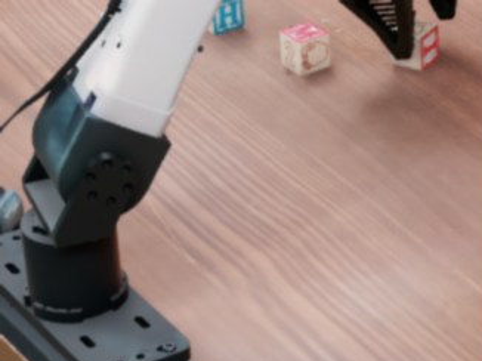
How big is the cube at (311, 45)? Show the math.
Real size ≈ 4.3 cm
Opposite edges: (281, 56), (329, 40)
Size in pixels = √((329 - 281)² + (56 - 40)²) = 51 px
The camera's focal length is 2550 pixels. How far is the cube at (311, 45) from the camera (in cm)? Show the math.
Distance = focal length · real size / size in pixels = 2550 · 4.3 / 51 = 215.0 cm
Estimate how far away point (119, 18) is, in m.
1.61
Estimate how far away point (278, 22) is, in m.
2.13
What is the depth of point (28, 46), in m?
2.10
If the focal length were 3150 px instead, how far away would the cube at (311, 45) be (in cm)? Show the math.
Distance = focal length · real size / size in pixels = 3150 · 4.3 / 51 = 265.6 cm
